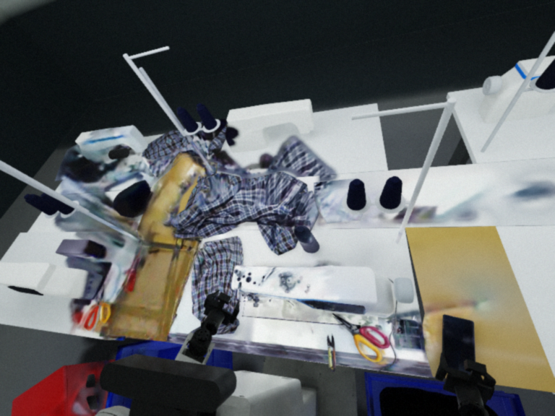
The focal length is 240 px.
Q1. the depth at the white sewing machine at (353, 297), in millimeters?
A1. 748 millimetres

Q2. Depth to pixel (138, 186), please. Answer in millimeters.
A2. 1586 millimetres

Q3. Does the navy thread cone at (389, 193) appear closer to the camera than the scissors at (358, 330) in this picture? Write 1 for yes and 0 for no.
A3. 1

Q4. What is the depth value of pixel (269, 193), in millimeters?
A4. 1284 millimetres

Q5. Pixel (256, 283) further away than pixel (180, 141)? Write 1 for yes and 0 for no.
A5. 0

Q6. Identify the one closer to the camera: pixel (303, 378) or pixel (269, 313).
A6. pixel (269, 313)

